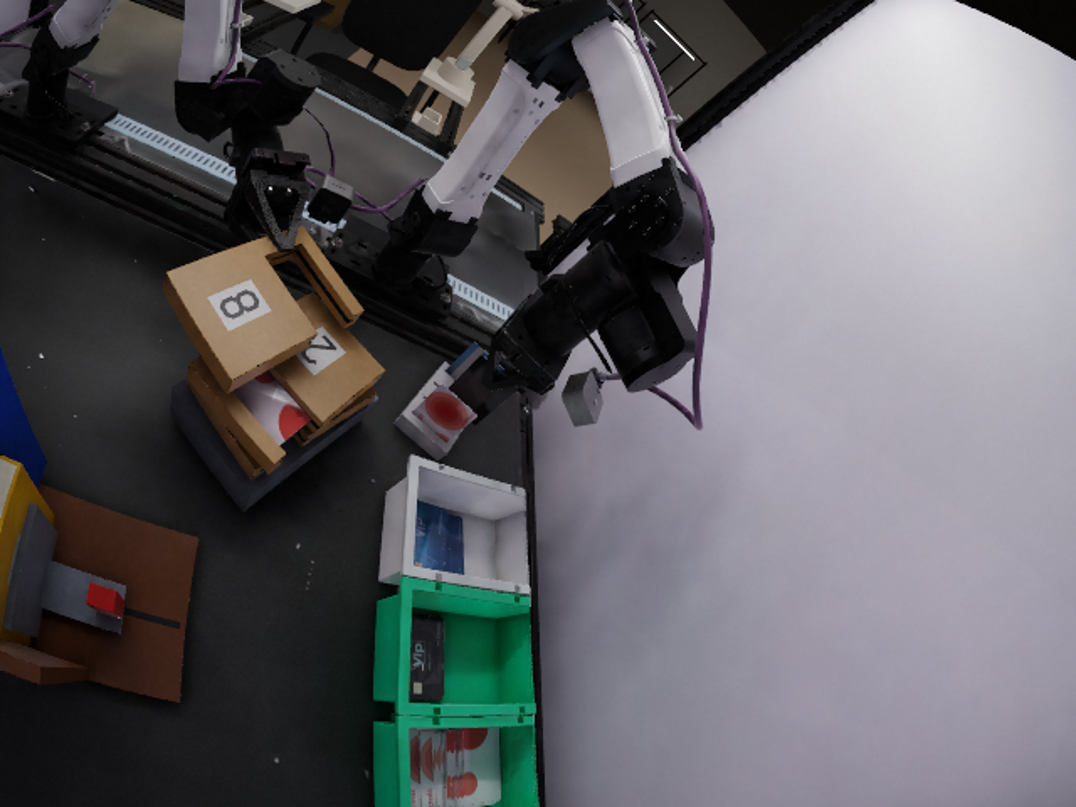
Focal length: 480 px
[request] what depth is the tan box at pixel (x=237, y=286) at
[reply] Roughly 13.5 inches.
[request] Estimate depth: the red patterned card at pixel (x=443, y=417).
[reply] Roughly 21.3 inches.
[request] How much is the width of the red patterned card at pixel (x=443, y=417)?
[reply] Roughly 2.1 inches.
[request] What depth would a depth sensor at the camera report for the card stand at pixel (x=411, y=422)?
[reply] Roughly 21.4 inches.
